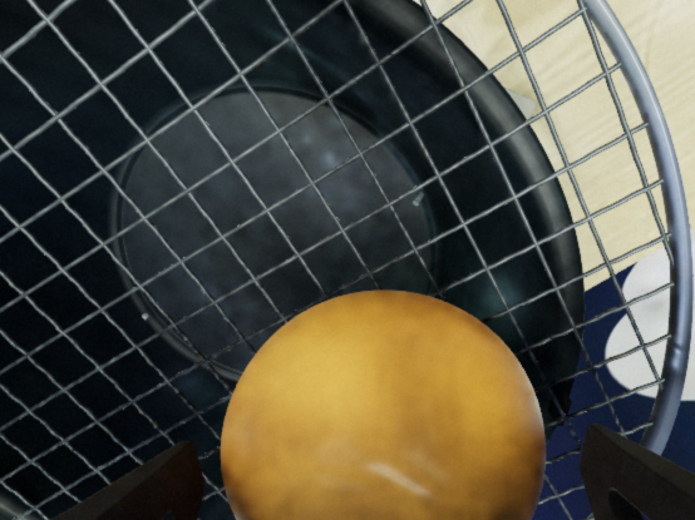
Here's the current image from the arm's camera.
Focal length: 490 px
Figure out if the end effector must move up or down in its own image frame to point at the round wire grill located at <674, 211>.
Up
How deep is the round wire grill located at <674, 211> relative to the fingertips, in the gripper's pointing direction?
2.3 cm
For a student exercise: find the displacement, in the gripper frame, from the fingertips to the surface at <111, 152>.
Left: 11.5 cm, up: 5.0 cm and forward: 13.0 cm
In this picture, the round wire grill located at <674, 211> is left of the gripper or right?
Right
